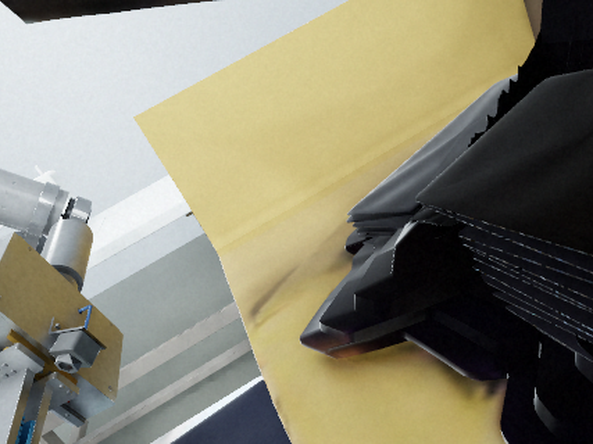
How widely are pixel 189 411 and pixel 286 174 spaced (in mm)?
1247

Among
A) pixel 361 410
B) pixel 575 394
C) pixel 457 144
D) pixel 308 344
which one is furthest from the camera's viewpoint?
pixel 457 144

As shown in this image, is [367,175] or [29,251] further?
[367,175]

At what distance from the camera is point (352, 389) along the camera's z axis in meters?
0.351

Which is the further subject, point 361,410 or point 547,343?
point 361,410

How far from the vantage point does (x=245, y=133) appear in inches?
28.08

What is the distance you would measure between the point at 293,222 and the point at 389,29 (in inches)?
12.80

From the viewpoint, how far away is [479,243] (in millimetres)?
281

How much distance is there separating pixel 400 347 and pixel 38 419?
26.1cm

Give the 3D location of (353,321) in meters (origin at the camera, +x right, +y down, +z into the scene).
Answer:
(0.041, 0.072, 0.348)

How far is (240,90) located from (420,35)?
0.954ft

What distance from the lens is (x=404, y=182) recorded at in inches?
18.16

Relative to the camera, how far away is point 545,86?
34.1cm

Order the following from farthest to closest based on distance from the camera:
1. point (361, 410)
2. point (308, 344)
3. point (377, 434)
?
point (308, 344) → point (361, 410) → point (377, 434)

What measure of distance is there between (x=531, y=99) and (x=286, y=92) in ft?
1.395

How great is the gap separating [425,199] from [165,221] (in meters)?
1.049

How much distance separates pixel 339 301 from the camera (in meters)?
0.382

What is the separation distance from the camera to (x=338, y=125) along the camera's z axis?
746 millimetres

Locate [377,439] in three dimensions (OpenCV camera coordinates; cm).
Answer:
(5.0, 13.5, 29.9)

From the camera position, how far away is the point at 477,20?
75.7 centimetres

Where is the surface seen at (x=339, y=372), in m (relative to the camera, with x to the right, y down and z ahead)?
(0.033, 0.117, 0.374)

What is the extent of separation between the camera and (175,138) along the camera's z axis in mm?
690

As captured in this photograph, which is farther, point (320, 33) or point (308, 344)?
point (320, 33)
